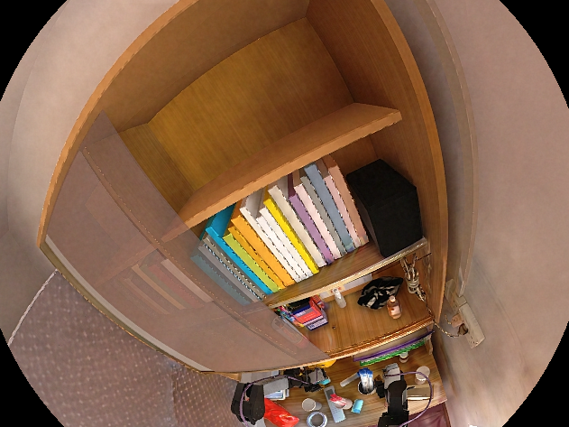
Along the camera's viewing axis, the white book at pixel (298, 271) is 0.46 m out.
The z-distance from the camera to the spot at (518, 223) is 0.15 m.
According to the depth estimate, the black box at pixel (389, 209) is 0.33 m from the camera.
